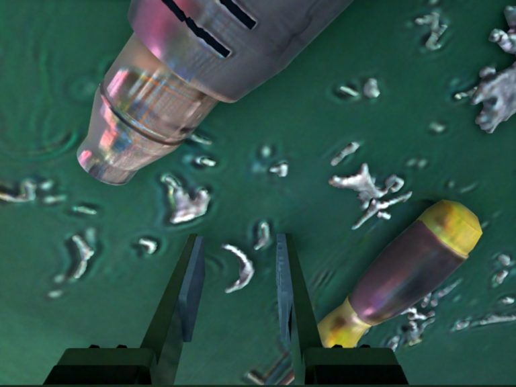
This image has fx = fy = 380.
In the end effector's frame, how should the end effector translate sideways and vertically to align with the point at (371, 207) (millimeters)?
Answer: Right by 63 mm, up by 24 mm
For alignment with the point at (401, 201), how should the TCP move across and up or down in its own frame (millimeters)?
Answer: Right by 77 mm, up by 27 mm
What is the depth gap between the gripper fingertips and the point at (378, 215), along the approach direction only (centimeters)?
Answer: 0.6 cm
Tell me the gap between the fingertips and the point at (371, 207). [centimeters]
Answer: 6.8 cm
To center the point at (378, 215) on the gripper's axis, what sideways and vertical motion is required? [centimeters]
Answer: Right by 6.7 cm, up by 1.9 cm
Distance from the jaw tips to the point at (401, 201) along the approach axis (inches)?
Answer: 0.2 in
